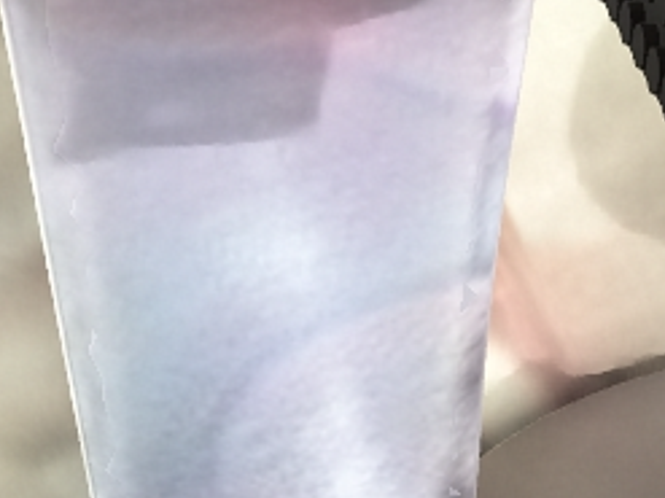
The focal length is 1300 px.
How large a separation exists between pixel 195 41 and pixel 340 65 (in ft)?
0.047

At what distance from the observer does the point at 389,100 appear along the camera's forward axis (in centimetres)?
12.8

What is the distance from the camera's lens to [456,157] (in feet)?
0.441

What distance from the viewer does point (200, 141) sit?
12.8 centimetres

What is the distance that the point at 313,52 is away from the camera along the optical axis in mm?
123

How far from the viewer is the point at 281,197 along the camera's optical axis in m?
0.135

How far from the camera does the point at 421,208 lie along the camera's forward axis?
5.46 inches

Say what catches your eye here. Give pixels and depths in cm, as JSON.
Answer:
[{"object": "milky cutlery case", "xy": [227, 205], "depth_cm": 13.5}]

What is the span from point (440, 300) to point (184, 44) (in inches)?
1.82

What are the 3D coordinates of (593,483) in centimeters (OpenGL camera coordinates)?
(4.3, -3.9, -21.9)

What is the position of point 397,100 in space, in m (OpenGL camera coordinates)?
(0.006, 0.015, -0.128)

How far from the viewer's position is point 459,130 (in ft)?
0.433

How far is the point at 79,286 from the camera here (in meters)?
0.141

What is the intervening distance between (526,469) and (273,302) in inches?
3.85
